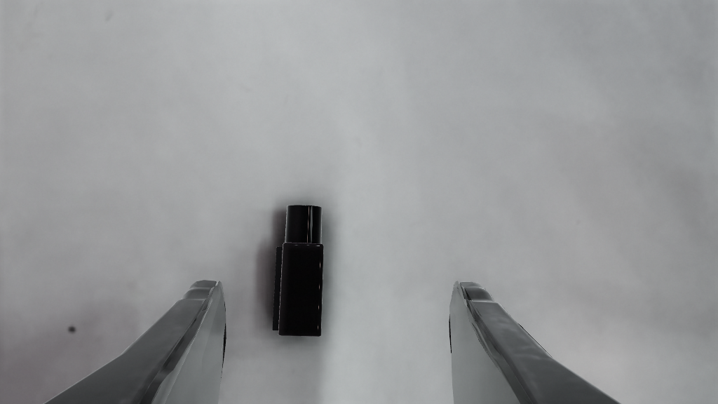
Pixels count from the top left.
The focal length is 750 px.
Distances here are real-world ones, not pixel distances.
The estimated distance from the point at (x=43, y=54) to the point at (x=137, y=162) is 3.8cm.
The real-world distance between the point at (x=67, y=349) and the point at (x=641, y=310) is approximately 15.6cm.
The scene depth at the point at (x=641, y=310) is 21.0cm.
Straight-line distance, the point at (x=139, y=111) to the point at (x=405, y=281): 8.6cm.
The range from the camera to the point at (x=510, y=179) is 21.0cm.
